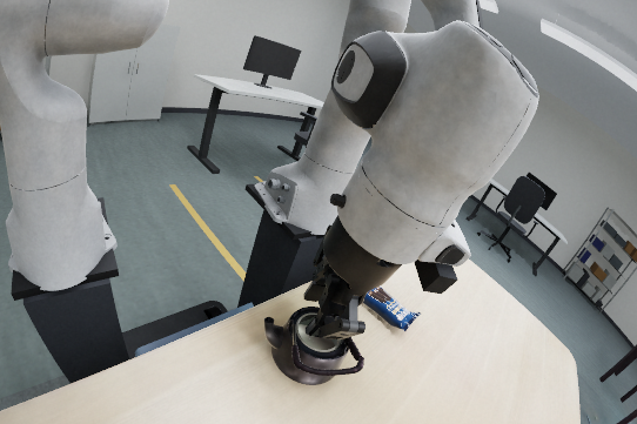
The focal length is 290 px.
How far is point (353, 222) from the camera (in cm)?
21.4
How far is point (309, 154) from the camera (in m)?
0.531
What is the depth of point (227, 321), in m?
0.361
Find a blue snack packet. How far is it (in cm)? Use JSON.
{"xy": [391, 316], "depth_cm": 45.3}
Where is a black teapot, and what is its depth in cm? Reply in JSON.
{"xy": [312, 355], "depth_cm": 30.6}
